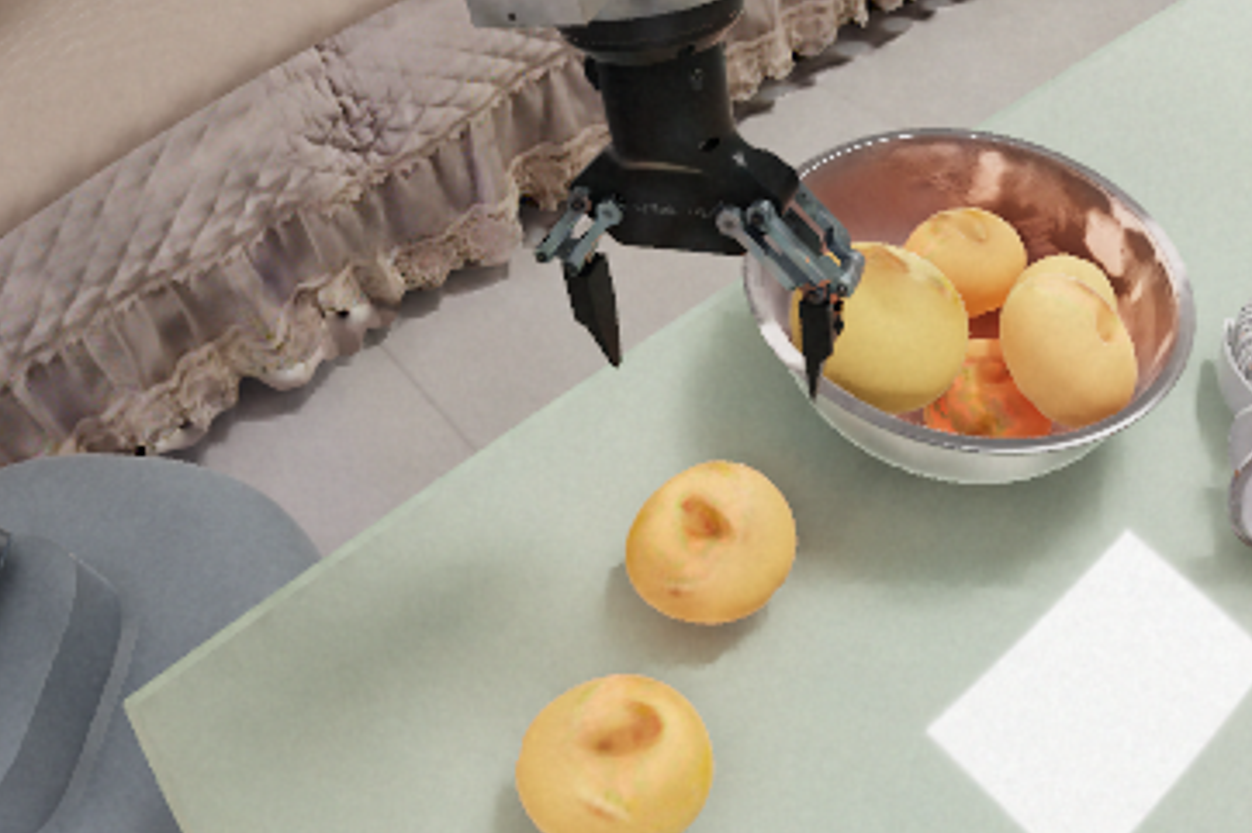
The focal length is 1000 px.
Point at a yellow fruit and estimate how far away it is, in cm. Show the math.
Pixel: (714, 554)
Opposite edges: (626, 540), (794, 540)
Apparent size = 794 - 626 = 168 px
Actual size ≈ 8.6 cm
Distance = focal length · actual size / apparent size = 1000 · 8.6 / 168 = 51.2 cm
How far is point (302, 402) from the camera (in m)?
1.22
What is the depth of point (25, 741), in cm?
61.3
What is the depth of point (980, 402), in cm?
50.5
